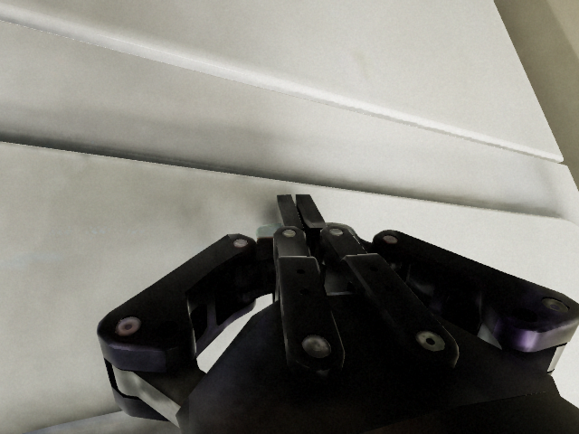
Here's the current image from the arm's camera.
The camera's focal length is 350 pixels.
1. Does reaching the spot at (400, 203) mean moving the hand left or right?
Right
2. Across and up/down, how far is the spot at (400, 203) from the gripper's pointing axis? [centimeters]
7.4 cm to the right / 1.3 cm down
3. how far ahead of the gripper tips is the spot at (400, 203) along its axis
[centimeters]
3.3 cm
